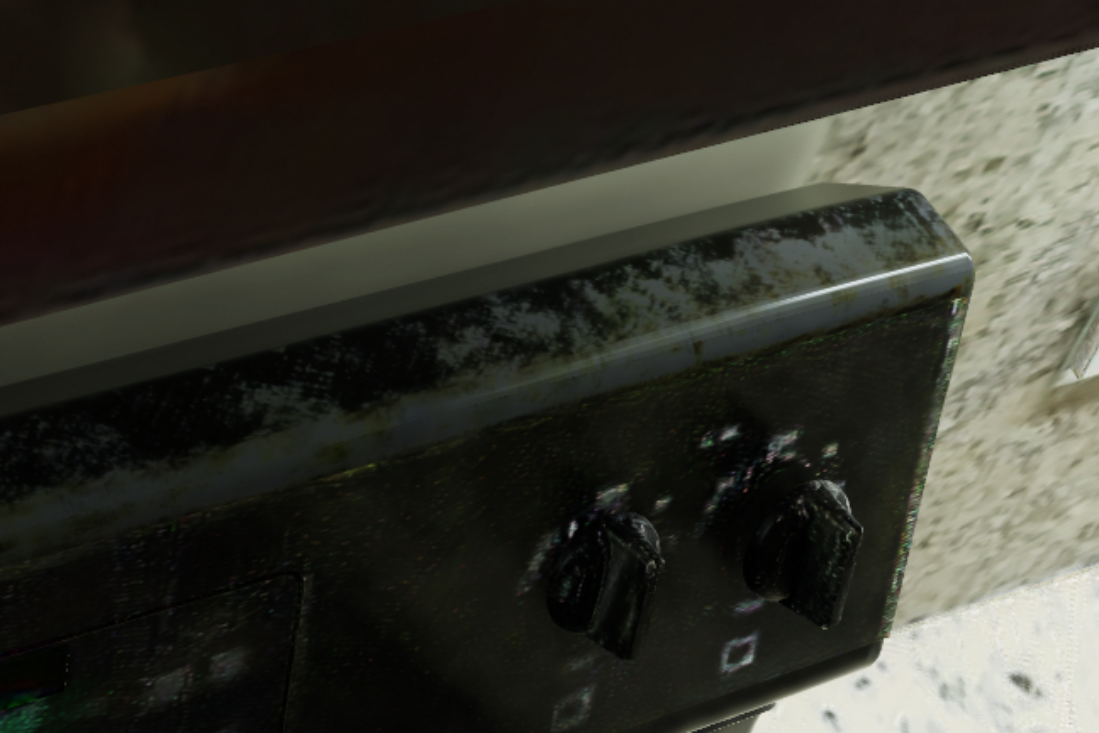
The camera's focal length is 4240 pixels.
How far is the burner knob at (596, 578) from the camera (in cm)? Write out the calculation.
Physical size ≈ 3.3 cm
Edge pixels: (554, 568), (656, 593)
Size in the image = sqrt((656 - 554)^2 + (593 - 568)^2) = 105 px
Depth = focal length * physical size / size in the image = 4240 * 3.3 / 105 = 133.3 cm
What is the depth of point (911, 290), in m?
1.367
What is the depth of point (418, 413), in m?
1.239
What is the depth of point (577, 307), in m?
1.293
